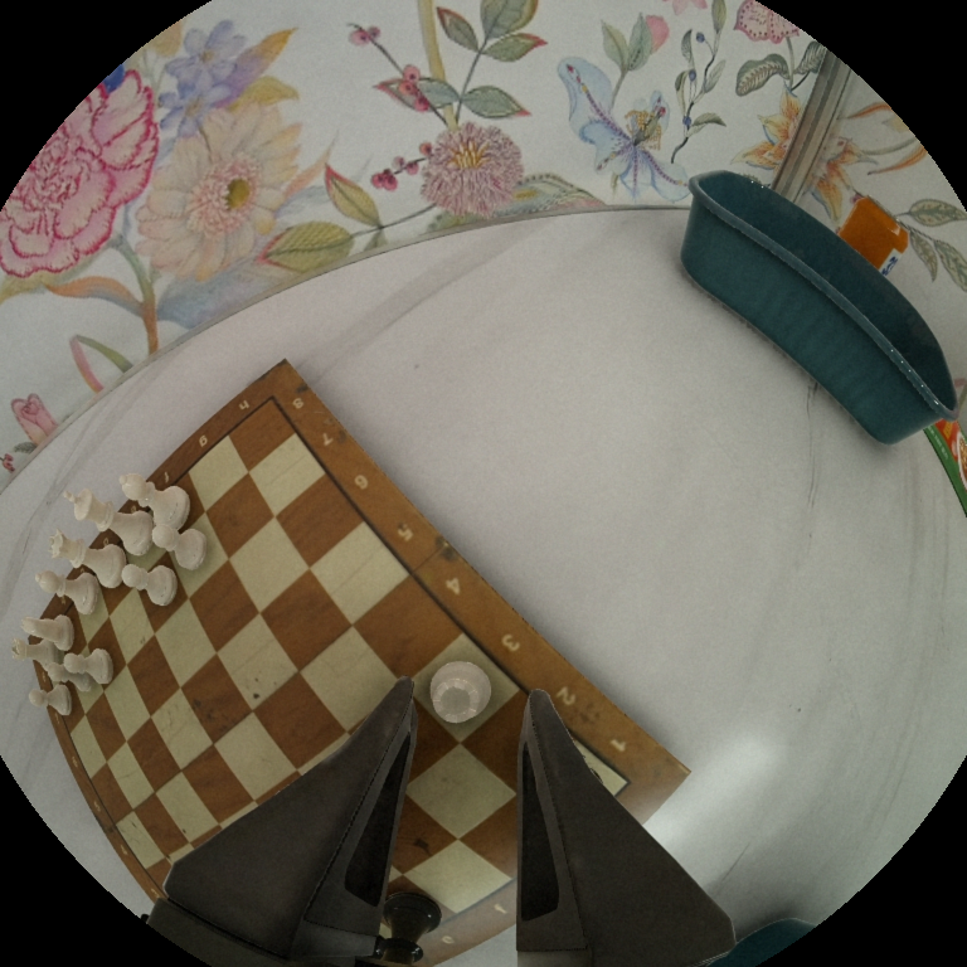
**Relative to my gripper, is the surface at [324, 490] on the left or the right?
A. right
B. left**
B. left

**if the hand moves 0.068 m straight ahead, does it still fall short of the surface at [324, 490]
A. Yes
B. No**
B. No

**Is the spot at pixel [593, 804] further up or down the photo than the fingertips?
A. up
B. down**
B. down

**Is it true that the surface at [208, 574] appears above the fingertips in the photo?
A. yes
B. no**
A. yes

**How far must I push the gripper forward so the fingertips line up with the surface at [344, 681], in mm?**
8 mm

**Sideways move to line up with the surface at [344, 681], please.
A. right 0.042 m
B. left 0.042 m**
B. left 0.042 m

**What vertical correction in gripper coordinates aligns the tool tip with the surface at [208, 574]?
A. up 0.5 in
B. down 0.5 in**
A. up 0.5 in

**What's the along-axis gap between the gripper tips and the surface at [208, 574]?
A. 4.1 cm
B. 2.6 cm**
B. 2.6 cm

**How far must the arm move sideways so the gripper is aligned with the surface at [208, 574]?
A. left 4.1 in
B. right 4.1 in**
A. left 4.1 in

